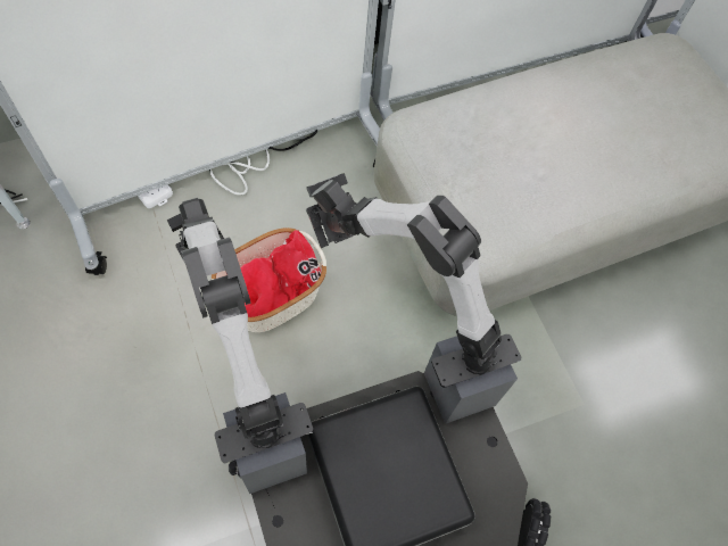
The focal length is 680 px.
What's the distance between the white basket @ 263,321 and the white power strip @ 160,195?
1) 3.7 feet 2) 1.9 feet
Answer: 2) 1.9 feet
Judge whether the point at 348,253 lies more than 4 feet away from the camera.
1) No 2) Yes
Answer: 2) Yes
What's the camera's distance to the white power strip @ 160,195?
1) 6.9 feet 2) 1.6 feet 3) 14.4 feet 4) 3.3 feet
Answer: 1) 6.9 feet
Give me the range from the camera to the white basket @ 263,321.
1) 6.1 feet 2) 2.3 feet 3) 3.8 feet
Answer: 1) 6.1 feet
